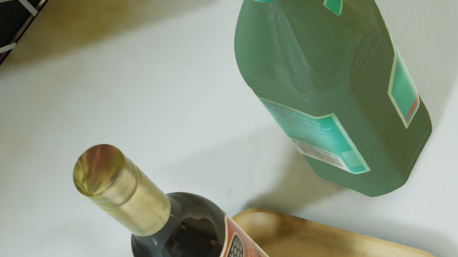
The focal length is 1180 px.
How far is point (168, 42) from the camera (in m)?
0.907
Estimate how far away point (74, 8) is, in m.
0.958
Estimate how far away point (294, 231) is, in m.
0.792
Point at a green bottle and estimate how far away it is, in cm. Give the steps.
Pixel: (352, 124)
Opposite edges: (273, 117), (400, 56)
Apparent span = sqrt((400 - 273)^2 + (117 - 56)^2) = 141 px
True span ≈ 8.4 cm
Depth = focal length * true span / apparent span = 1180 * 8.4 / 141 = 70.3 cm
